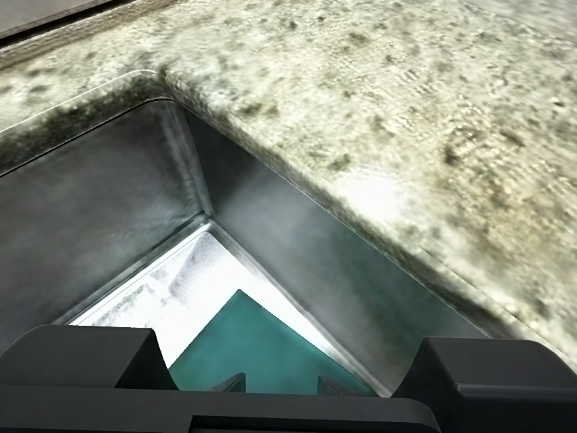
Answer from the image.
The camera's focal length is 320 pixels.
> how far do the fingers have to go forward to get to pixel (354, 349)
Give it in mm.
58 millimetres
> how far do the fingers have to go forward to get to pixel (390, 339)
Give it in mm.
28 millimetres
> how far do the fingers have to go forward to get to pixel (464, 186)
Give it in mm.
14 millimetres
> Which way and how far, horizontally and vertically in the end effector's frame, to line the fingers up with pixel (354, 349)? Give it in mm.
48 millimetres right; 39 millimetres down
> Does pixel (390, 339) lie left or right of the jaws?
right
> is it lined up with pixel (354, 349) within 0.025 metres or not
no
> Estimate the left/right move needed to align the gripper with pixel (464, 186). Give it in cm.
7.3 centimetres right
